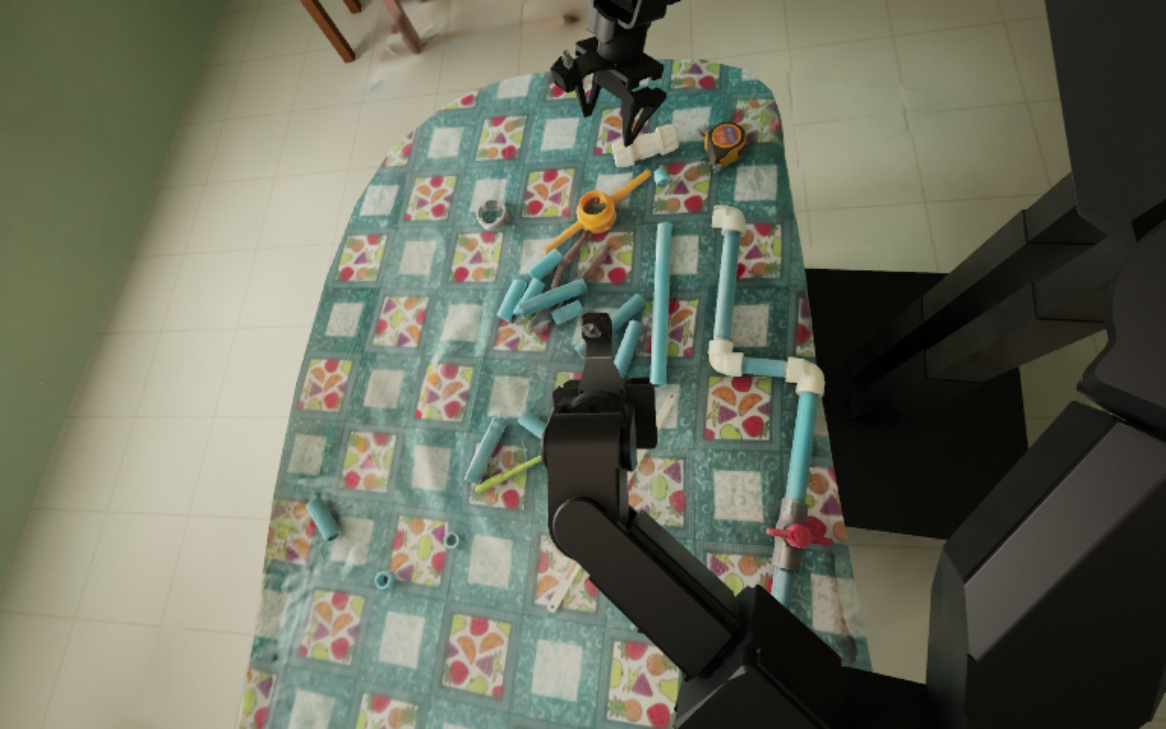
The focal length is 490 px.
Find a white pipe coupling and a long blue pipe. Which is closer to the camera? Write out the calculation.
White pipe coupling: pixel (667, 140), depth ≈ 74.3 cm
Long blue pipe: pixel (662, 339), depth ≈ 66.7 cm
Comparison: 66.7 < 74.3
Closer: long blue pipe
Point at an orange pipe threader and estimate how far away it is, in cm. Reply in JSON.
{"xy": [589, 199], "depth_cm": 74.8}
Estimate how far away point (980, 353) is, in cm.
64.7
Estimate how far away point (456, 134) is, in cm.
86.5
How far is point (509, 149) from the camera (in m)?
0.83
